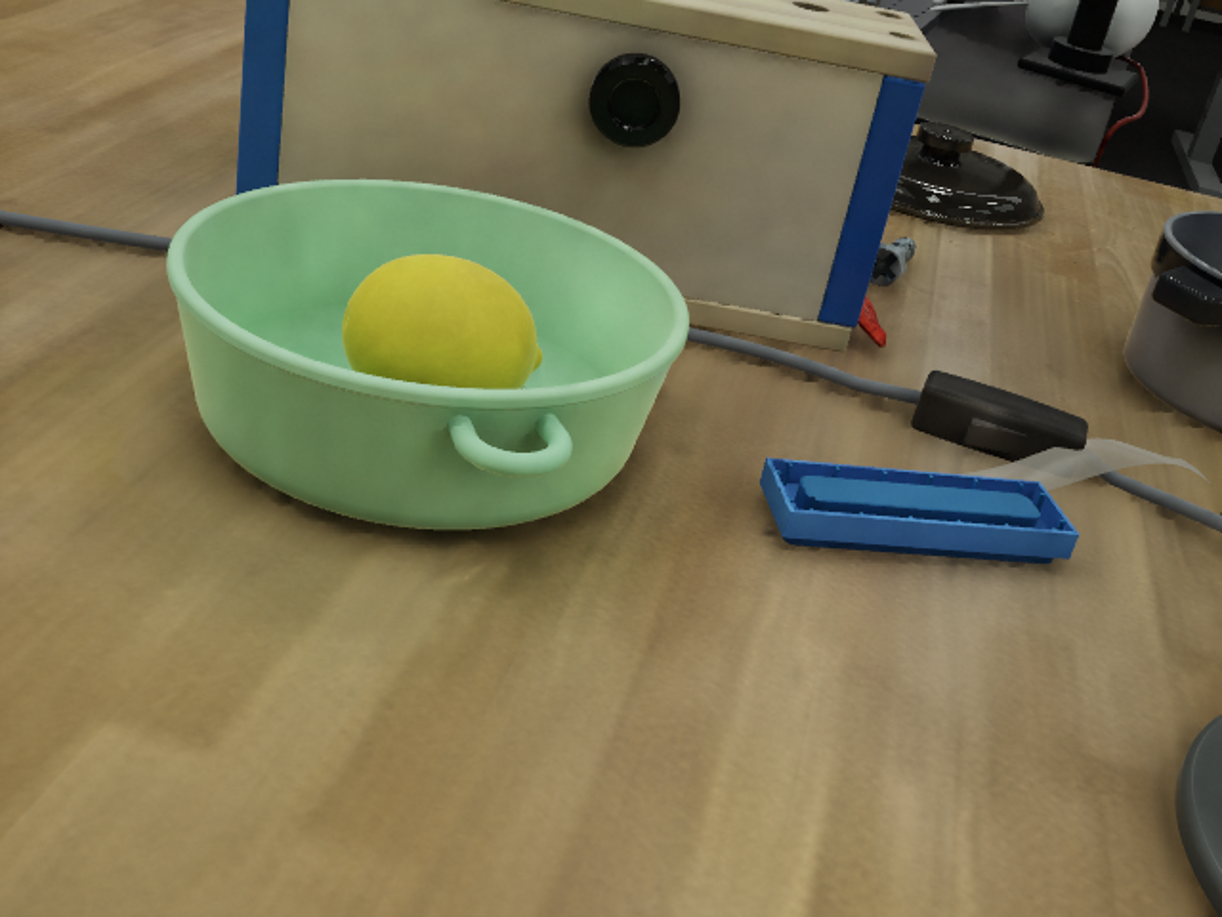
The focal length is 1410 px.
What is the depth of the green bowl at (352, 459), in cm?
39.1
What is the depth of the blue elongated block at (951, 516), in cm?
45.8
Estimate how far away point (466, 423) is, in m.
0.37
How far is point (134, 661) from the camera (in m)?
0.33
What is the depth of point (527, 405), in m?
0.37
